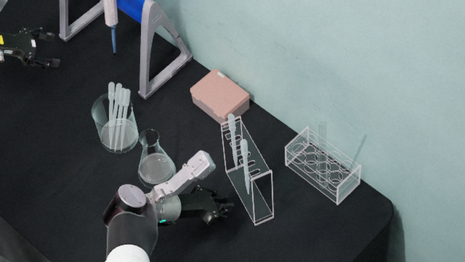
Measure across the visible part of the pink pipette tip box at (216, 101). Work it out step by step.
Physical size ≈ 9.8 cm
Edge pixels: (207, 114), (233, 81)
Apparent size = √((233 − 207)² + (114 − 81)²) = 42 px
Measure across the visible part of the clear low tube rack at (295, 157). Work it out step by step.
Physical size ≈ 17.4 cm
Edge pixels: (291, 140), (354, 189)
Apparent size = √((354 − 291)² + (189 − 140)²) = 80 px
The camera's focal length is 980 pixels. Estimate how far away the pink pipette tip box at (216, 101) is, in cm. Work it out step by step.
Depth = focal length × physical size ÷ apparent size = 980 × 9.8 ÷ 42 = 228.7 cm
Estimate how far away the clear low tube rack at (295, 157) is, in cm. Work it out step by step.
Depth = focal length × physical size ÷ apparent size = 980 × 17.4 ÷ 80 = 213.2 cm
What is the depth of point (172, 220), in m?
1.950
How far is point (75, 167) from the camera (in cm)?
224.7
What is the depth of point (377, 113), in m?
1.936
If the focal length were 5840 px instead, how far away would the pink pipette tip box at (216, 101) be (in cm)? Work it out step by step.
Depth = focal length × physical size ÷ apparent size = 5840 × 9.8 ÷ 42 = 1362.7 cm
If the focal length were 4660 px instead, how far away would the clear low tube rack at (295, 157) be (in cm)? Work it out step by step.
Depth = focal length × physical size ÷ apparent size = 4660 × 17.4 ÷ 80 = 1013.5 cm
